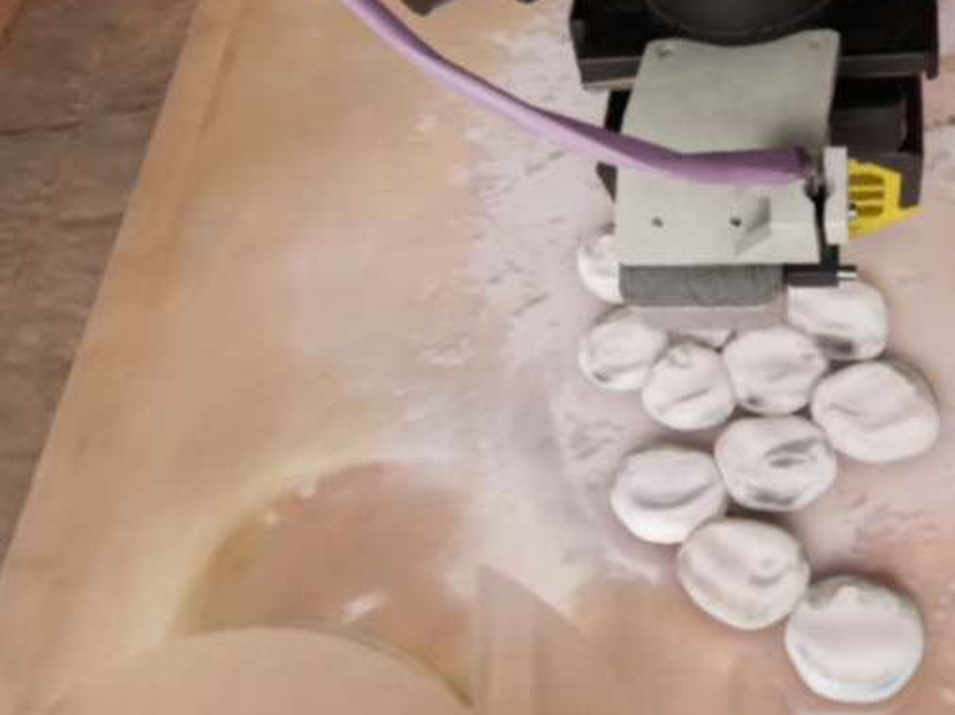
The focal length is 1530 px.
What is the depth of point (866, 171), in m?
0.441
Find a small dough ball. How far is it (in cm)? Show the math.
Location: (872, 621)
Edge pixels: (790, 615), (916, 665)
Size in the image = √((916 - 790)² + (665 - 615)²) = 136 px
Actual size ≈ 3.3 cm
Distance = focal length × actual size / size in the image = 1530 × 3.3 / 136 = 37.1 cm
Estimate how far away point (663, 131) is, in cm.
40.1
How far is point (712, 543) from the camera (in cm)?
41.4
